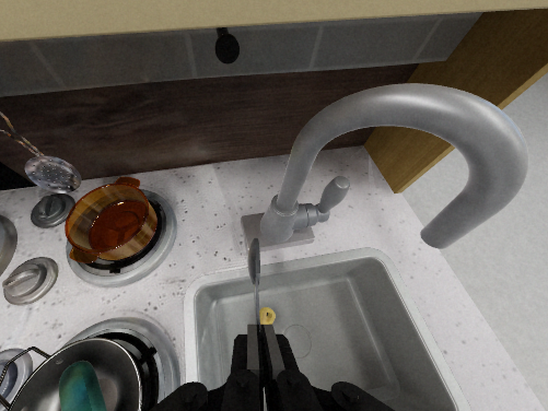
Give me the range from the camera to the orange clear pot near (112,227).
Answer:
8.8 inches, roughly.
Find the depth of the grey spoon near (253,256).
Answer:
Its depth is about 5.7 inches.
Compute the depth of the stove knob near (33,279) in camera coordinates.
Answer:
I'd estimate 7.5 inches.
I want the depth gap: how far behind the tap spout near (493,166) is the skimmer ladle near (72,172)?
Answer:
3.3 inches farther.
